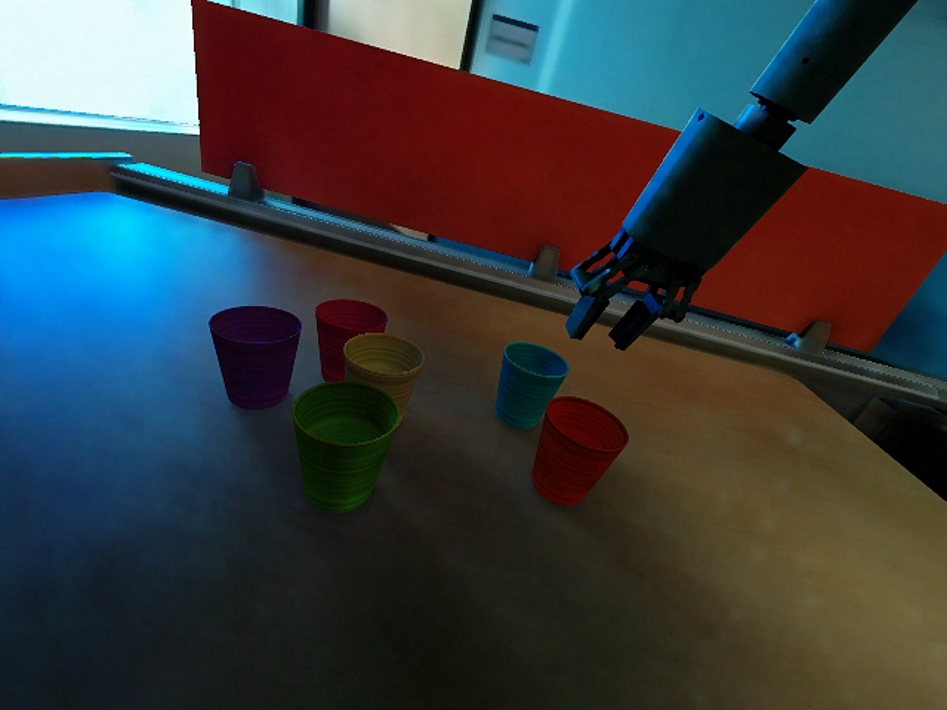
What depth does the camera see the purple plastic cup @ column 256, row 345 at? 348 millimeters
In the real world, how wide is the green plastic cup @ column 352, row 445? 66 millimeters
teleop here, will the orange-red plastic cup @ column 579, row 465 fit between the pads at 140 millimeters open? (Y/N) Y
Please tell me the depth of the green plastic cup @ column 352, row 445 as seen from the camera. 270 millimeters
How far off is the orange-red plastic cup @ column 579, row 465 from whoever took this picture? 344 millimeters
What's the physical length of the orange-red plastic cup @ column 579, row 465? 103 millimeters
